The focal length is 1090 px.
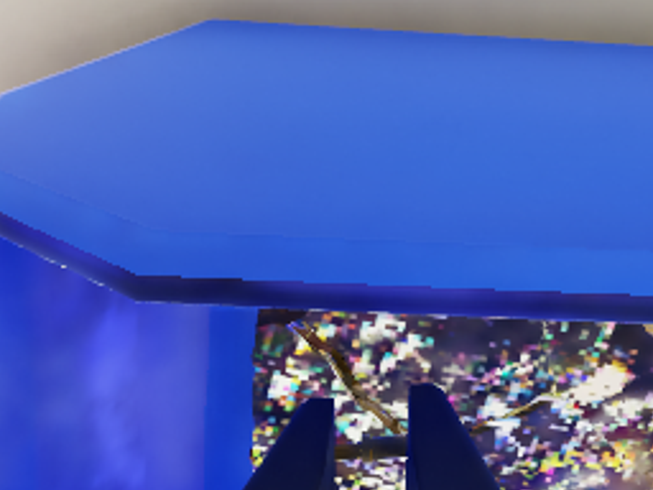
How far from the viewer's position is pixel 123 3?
126mm

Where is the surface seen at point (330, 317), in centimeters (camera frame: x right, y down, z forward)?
(0.1, 0.9, 13.9)

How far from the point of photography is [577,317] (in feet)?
0.24

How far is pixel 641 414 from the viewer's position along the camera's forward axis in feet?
0.47

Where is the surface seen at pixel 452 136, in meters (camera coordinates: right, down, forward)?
(0.012, -0.010, 0.100)

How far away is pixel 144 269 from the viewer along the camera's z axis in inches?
2.91

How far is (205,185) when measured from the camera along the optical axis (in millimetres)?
91

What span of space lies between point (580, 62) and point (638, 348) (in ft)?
0.14

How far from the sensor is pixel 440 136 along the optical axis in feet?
0.33

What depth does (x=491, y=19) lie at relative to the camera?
0.12 meters

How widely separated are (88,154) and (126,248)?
0.02 metres

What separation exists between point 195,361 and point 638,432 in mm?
62

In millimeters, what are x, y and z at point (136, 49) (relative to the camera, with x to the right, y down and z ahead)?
(-20, -20, 116)

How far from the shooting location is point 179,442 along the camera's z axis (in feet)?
0.51

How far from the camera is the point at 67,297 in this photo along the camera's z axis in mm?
124
